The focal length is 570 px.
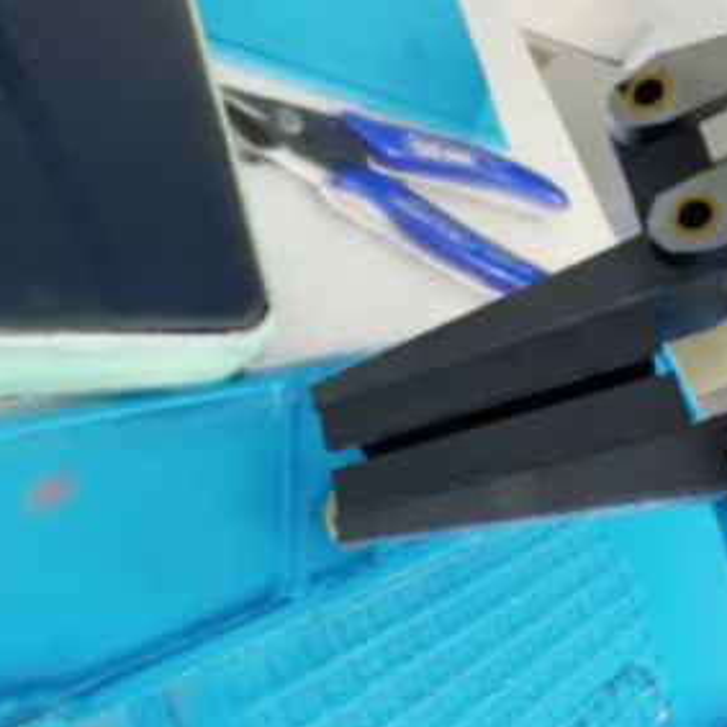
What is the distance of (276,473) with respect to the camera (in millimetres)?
118

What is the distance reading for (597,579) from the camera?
152 mm

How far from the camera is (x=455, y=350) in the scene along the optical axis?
8.9cm

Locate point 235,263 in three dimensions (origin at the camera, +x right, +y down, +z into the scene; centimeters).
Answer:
(-2.3, -1.6, 10.8)

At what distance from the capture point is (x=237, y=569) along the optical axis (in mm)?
105

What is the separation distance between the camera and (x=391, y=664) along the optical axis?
111 mm

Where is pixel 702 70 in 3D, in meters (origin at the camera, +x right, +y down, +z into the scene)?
(0.046, -0.038, 0.081)

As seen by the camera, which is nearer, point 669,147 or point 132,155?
point 669,147

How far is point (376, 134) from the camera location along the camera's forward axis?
0.568 feet

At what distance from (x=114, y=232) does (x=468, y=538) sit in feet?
0.317

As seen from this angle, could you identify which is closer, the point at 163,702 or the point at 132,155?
the point at 163,702

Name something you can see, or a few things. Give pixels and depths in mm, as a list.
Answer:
- blue cutting pliers (319, 137): 162 mm
- black phone (34, 104): 102 mm

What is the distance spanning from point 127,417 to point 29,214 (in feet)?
0.120

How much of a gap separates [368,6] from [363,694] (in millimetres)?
212

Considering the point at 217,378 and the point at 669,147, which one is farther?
the point at 217,378

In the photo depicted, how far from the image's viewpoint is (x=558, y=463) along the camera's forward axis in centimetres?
7.7

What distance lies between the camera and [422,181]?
0.619 feet

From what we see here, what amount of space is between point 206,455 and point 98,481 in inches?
0.79
